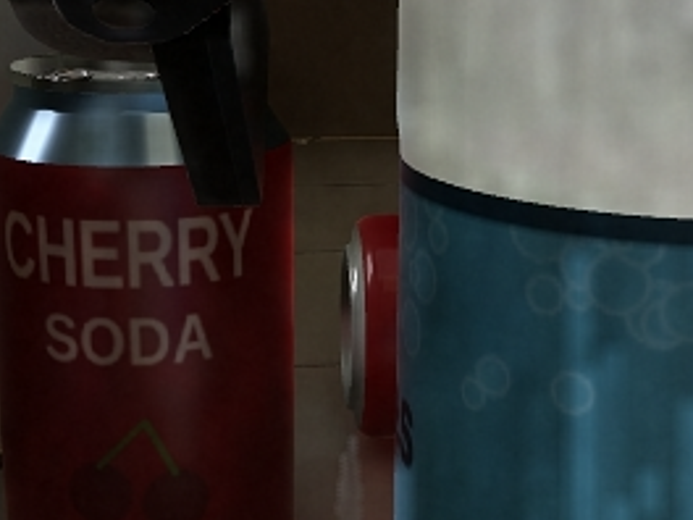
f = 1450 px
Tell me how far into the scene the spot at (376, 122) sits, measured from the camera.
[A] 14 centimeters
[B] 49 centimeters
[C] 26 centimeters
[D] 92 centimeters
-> D
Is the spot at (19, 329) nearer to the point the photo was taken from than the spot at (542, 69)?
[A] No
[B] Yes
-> A
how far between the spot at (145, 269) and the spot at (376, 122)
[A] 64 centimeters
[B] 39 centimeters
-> A
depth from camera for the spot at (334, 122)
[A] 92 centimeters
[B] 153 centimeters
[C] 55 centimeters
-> A
